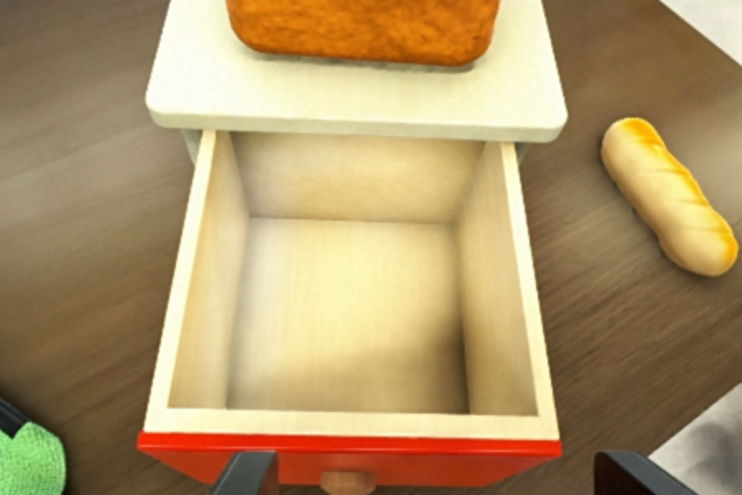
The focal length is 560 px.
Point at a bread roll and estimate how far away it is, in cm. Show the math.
Location: (638, 165)
Edges: (613, 124), (722, 273)
Size in the image = √((722 − 613)² + (273 − 124)²) = 185 px
Real size ≈ 9.7 cm
Distance from the camera = focal length × real size ÷ size in the image = 560 × 9.7 ÷ 185 = 29.4 cm
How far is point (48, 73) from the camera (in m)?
0.34
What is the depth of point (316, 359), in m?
0.24
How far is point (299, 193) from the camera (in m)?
0.26
